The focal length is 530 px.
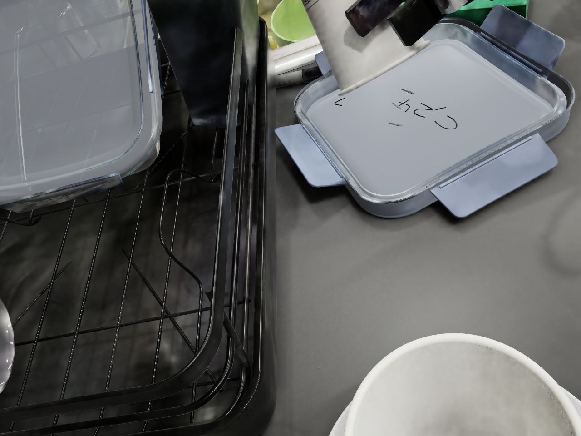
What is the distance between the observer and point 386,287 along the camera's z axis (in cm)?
33.4

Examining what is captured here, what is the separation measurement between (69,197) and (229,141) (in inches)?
6.22

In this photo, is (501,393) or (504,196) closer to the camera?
(501,393)

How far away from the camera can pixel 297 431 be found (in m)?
0.29

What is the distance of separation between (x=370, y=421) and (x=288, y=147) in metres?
0.24

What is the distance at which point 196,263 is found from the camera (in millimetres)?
376

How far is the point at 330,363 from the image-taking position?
314mm

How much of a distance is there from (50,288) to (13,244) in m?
0.12

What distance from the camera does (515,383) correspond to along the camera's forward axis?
0.20 metres

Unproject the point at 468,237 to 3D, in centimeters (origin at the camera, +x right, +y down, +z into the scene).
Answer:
(11.3, 1.3, 33.9)

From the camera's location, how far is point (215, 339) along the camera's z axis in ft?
0.67

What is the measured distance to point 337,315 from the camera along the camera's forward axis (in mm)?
332

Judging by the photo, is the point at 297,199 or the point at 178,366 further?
the point at 297,199

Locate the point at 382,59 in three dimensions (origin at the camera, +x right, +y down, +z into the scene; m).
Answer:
(0.067, -0.115, 0.388)

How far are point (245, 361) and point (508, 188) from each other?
0.20 m

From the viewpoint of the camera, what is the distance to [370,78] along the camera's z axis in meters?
0.39

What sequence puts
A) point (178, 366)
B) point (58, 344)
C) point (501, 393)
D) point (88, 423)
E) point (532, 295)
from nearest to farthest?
point (501, 393) < point (88, 423) < point (532, 295) < point (178, 366) < point (58, 344)
